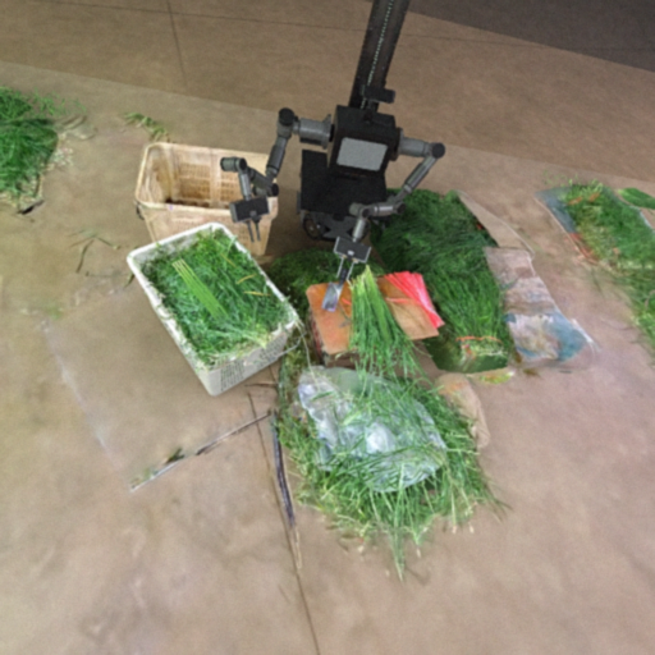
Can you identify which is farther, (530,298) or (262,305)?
(530,298)

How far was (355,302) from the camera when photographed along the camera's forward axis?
1.853 metres

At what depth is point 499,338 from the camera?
2.156 m

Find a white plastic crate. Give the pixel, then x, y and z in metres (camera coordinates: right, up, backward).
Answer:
[209, 380], at (-0.490, -0.220, -1.644)

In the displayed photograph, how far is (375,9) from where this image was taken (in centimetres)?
162.0

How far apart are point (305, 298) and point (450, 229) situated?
1.046 metres

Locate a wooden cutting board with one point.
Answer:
(338, 335)

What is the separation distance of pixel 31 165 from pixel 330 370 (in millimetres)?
2082

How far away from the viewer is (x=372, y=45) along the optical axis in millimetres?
1764

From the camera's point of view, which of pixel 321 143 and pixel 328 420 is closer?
pixel 328 420

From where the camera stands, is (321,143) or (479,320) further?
(479,320)

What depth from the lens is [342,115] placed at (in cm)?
183.7

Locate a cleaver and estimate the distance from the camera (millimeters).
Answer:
(328, 302), 1848 millimeters

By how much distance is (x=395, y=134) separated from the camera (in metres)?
1.845

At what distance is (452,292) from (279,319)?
0.988m

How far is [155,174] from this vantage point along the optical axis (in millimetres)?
2190

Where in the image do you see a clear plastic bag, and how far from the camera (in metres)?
(308,389), 1.815 metres

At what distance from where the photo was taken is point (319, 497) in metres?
1.679

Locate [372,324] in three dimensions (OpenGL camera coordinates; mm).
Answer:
(207, 15, -1808)

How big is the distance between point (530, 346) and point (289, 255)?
1.452m

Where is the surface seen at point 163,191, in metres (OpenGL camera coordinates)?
(-0.953, 0.790, -2.303)
